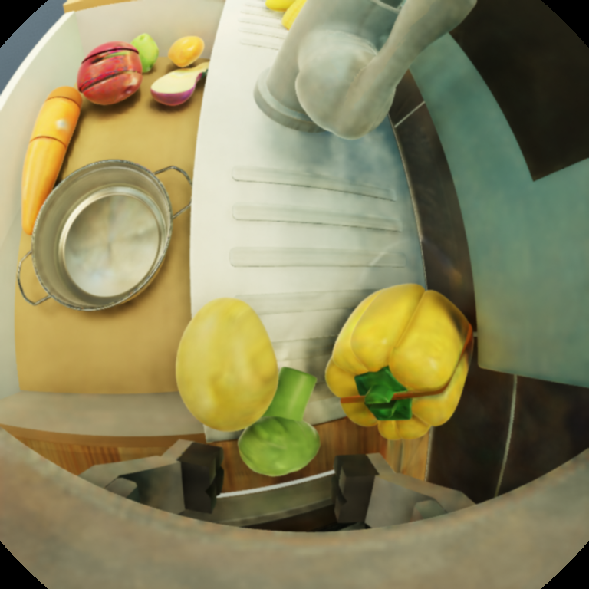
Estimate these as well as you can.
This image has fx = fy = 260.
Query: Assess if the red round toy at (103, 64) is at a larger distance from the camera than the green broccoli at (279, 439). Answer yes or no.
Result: Yes.
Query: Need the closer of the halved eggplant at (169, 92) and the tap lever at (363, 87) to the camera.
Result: Between the halved eggplant at (169, 92) and the tap lever at (363, 87), the one more in the foreground is the tap lever.
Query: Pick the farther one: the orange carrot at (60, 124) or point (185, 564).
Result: Of the two, the orange carrot at (60, 124) and point (185, 564), the farther is the orange carrot at (60, 124).
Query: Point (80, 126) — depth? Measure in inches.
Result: Point (80, 126) appears at a camera distance of 5.6 in.
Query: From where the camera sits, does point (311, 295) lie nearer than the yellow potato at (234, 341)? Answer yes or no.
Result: No.
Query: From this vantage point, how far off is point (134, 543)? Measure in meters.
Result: The z-distance from the camera to point (134, 543) is 0.018 m.
